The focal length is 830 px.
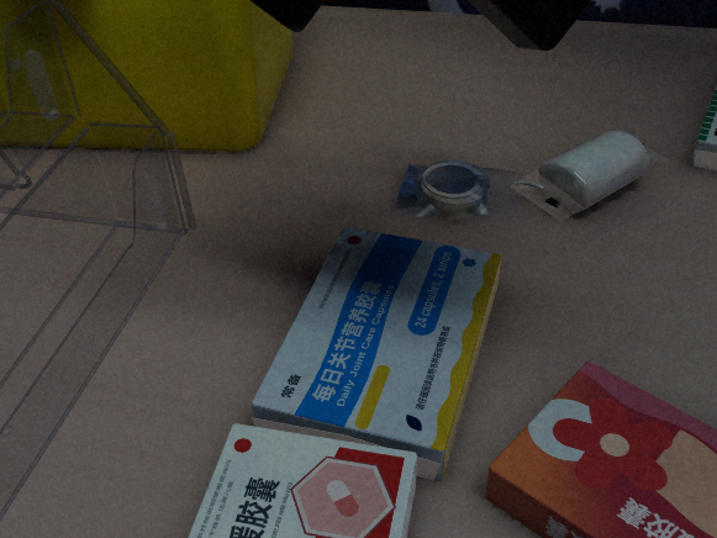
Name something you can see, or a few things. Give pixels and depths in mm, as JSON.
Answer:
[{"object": "small white roll", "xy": [583, 173], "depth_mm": 449}]

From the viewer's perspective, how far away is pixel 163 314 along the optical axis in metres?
0.410

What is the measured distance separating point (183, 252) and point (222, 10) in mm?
135

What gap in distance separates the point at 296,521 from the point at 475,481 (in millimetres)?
79

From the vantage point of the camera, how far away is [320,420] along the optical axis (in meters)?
0.331

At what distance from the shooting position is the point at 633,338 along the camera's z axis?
1.286 feet

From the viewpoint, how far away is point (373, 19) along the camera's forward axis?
0.658 m

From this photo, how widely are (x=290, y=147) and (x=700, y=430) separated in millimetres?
297

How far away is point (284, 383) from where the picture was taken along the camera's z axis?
34.6 centimetres

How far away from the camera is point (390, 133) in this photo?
531 mm

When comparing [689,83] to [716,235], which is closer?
[716,235]

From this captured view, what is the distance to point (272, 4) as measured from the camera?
0.294 meters

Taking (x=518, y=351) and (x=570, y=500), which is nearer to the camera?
(x=570, y=500)

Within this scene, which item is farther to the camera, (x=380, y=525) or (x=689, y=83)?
(x=689, y=83)

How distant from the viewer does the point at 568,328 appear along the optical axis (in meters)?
0.398

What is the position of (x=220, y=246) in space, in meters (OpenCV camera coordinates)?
(-0.075, -0.012, 0.449)

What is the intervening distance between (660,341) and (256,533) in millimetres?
211

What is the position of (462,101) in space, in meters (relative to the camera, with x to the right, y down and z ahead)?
(0.069, -0.111, 0.559)
